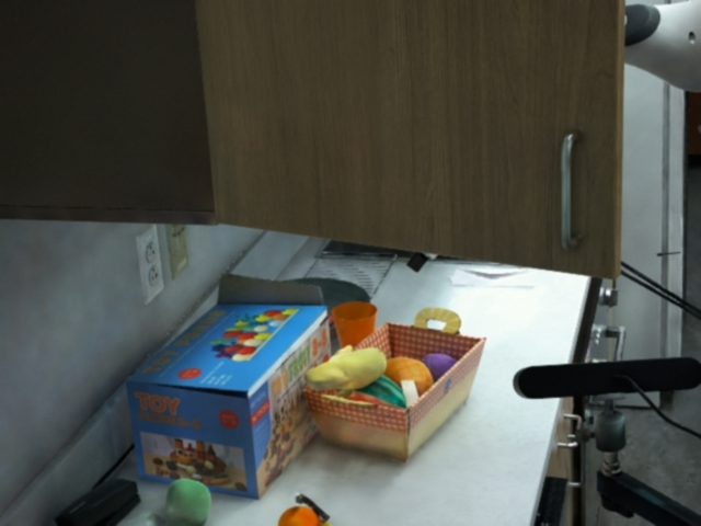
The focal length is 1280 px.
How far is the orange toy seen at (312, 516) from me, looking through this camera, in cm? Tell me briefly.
Looks like 170 centimeters.
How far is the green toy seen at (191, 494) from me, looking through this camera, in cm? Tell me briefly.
Looks like 174 centimeters.
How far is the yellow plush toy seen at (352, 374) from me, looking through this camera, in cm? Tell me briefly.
Looks like 188 centimeters.
